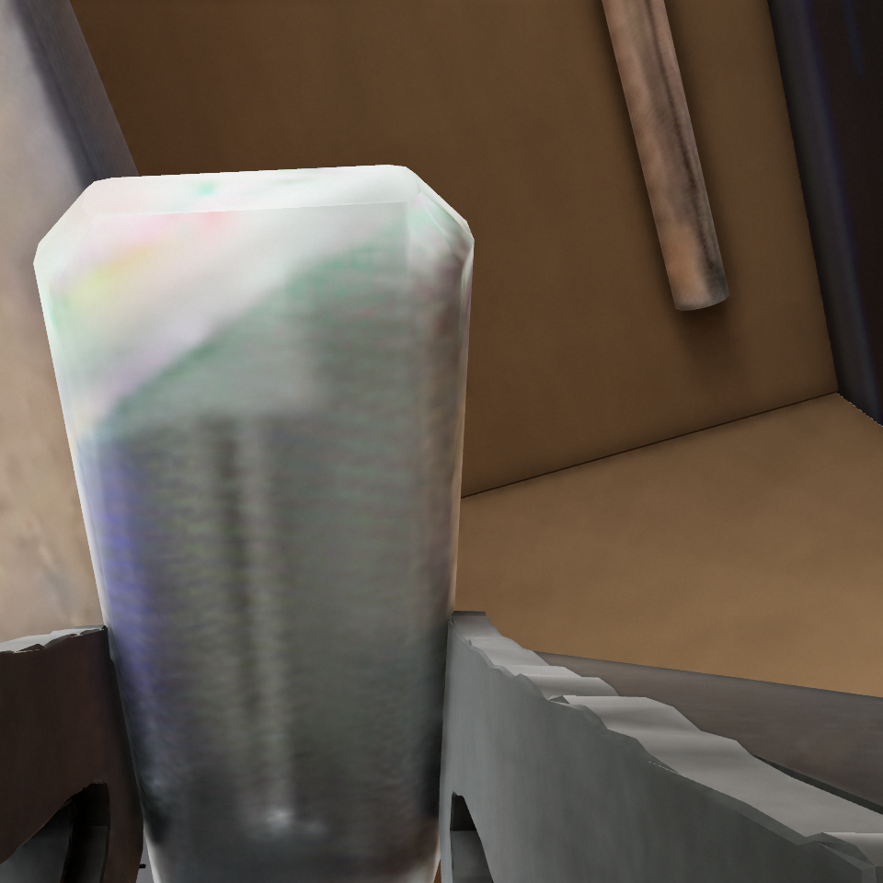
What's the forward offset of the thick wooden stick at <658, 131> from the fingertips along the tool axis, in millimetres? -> 155 millimetres.
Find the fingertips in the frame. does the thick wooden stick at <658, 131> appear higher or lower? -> Higher.
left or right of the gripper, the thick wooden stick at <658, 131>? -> Right.
